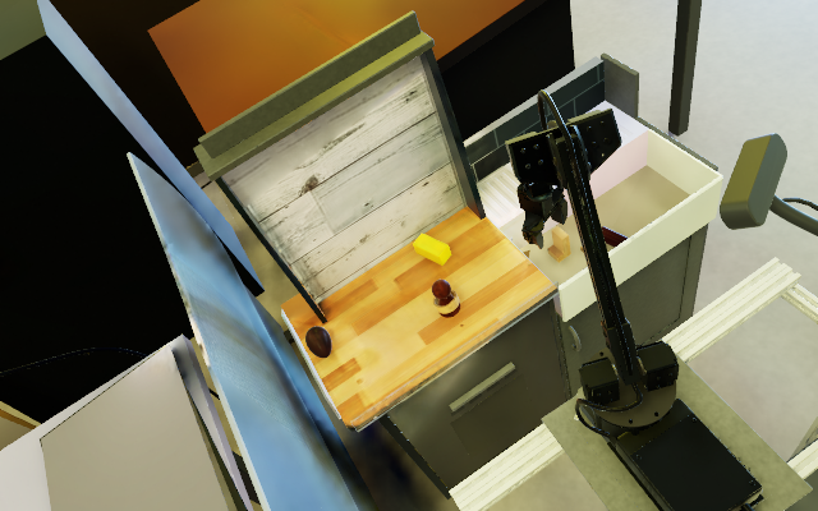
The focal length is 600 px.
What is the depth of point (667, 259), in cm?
113.5
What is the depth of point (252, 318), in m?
1.183
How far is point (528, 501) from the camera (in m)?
1.292
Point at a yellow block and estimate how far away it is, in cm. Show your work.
Pixel: (427, 249)
Edge pixels: (415, 241), (449, 257)
Size in pixels = sqrt((449 - 415)**2 + (257 - 241)**2) = 38 px
Real size ~ 6.7 cm
Distance = focal length * real size / size in pixels = 600 * 6.7 / 38 = 105.8 cm
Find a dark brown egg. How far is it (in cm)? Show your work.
Pixel: (313, 339)
Edge pixels: (308, 330), (330, 353)
Size in pixels = sqrt((330 - 308)**2 + (353 - 330)**2) = 32 px
Real size ~ 5.4 cm
Distance = focal length * real size / size in pixels = 600 * 5.4 / 32 = 101.2 cm
